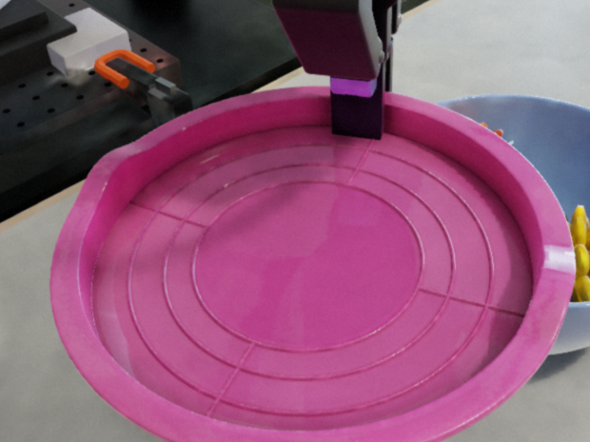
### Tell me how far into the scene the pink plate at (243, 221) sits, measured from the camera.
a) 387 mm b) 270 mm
b)

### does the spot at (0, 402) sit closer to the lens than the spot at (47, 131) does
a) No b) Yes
b)

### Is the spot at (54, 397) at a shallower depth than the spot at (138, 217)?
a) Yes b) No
b)

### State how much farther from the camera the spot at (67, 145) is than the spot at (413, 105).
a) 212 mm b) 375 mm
a)

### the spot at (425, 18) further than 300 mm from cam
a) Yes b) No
a)

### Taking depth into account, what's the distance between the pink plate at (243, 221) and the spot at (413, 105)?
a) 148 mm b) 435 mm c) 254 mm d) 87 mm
d)

